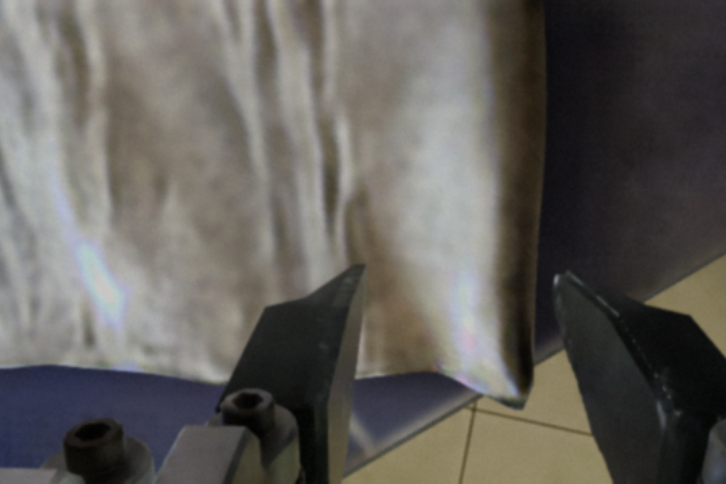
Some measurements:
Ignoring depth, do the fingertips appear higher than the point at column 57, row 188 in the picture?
No.

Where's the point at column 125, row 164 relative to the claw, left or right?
Left!

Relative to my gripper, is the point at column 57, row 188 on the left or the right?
Left, no doubt.

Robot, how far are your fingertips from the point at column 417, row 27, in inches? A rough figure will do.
Close to 2 inches.

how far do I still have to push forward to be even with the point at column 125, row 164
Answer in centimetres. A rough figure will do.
Around 3 centimetres forward.

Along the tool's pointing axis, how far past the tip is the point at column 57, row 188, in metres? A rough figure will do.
0.04 metres from the fingertips.

